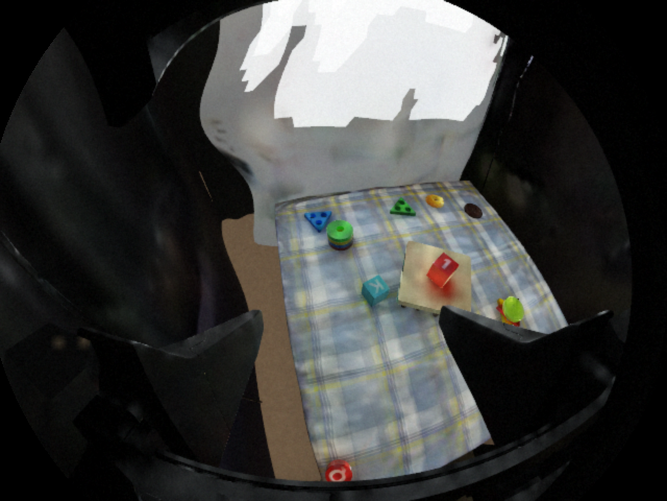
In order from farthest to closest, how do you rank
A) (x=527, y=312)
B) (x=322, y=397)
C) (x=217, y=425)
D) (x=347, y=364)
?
(x=527, y=312), (x=347, y=364), (x=322, y=397), (x=217, y=425)

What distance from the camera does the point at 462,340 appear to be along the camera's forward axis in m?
0.09

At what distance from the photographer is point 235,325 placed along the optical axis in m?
0.08

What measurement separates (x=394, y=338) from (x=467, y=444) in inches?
7.65

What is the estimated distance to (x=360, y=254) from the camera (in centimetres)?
40.9

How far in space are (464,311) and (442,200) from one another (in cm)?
45.3

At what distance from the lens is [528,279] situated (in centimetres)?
36.7

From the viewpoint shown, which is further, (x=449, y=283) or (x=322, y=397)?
(x=449, y=283)

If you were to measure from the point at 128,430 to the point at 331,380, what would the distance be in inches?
11.35

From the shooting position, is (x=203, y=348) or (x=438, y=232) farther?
(x=438, y=232)

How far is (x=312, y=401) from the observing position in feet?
0.87

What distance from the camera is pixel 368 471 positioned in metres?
0.21

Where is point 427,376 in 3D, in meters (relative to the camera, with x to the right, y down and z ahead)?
(0.129, 0.172, 0.282)

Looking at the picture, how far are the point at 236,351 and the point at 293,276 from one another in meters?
0.31

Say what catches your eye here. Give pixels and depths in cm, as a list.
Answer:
- red block [441,277]: 29.9 cm
- light green disc [515,305]: 31.4 cm
- blue block [370,287]: 33.6 cm

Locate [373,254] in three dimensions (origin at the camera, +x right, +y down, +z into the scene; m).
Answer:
(0.069, 0.006, 0.409)

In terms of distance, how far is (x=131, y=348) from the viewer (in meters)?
0.03

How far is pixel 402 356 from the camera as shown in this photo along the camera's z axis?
30.1cm
